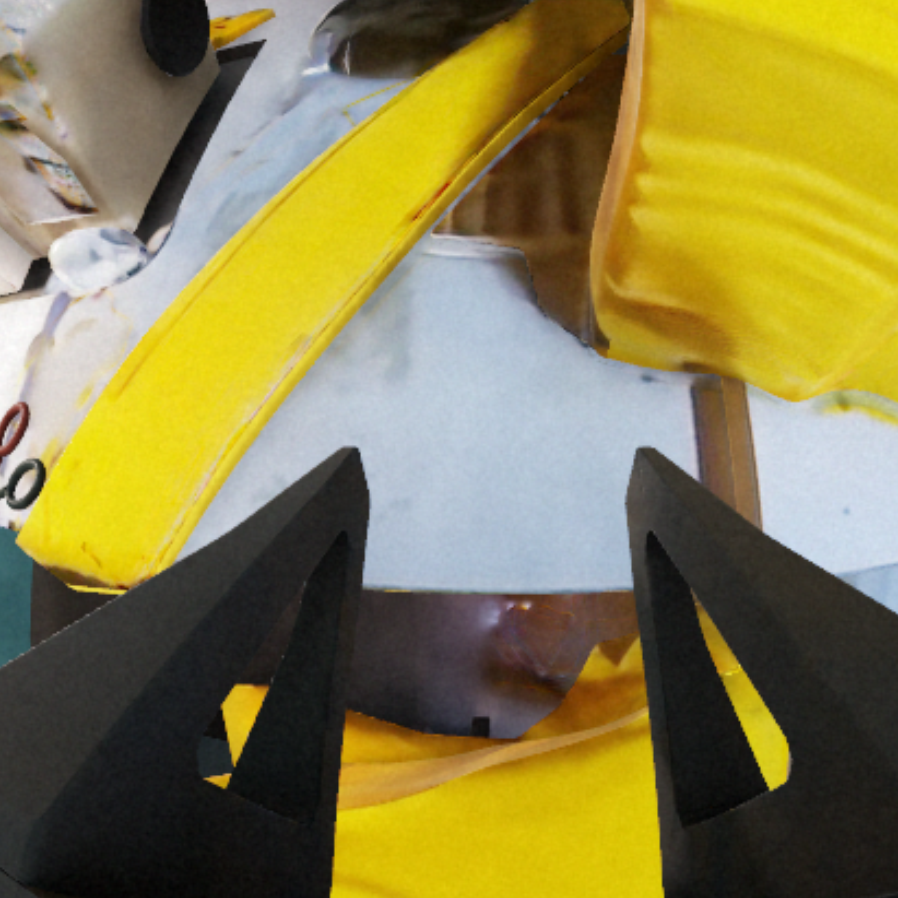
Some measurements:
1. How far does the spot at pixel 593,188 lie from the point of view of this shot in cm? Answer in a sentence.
The depth is 19.3 centimetres.
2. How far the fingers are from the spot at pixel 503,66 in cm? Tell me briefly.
21.0 centimetres, roughly.
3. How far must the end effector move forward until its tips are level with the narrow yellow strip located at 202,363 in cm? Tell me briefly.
Looks like 7.2 centimetres.
